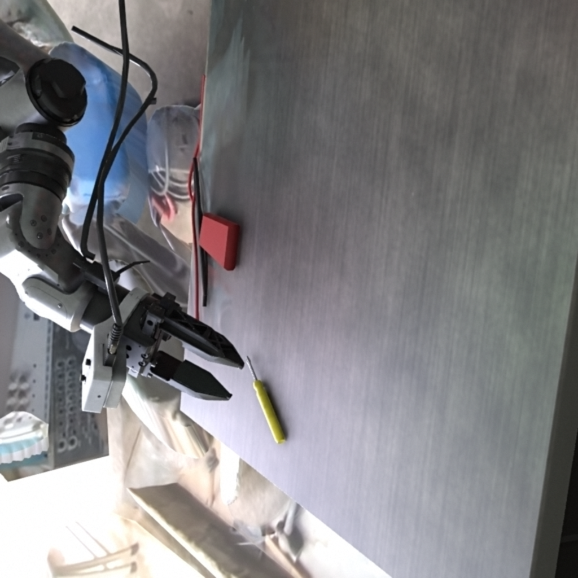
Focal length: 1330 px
(1) Who's closer to the camera, the yellow screwdriver at [259, 386] or the point at [462, 548]?
Solution: the point at [462, 548]
(2) For this image, determine the depth of the red box at [222, 242].
Solution: 46.8 inches
(3) Camera-to-point at [179, 458] range?
Solution: 121.7 inches
(4) the depth at the point at [272, 451]?
Solution: 45.5 inches
(5) what is distance of the point at [480, 519] to the camera
Solution: 35.7 inches
(6) Distance from camera: which is greater, the point at [275, 290] or the point at [455, 210]?
Solution: the point at [275, 290]
(7) Taking depth into account, what's the distance between the yellow screwdriver at [259, 386] and the red box at [222, 242]?
Solution: 5.3 inches
(8) From this vantage point, how far off is the point at [214, 355]?
Solution: 43.6 inches
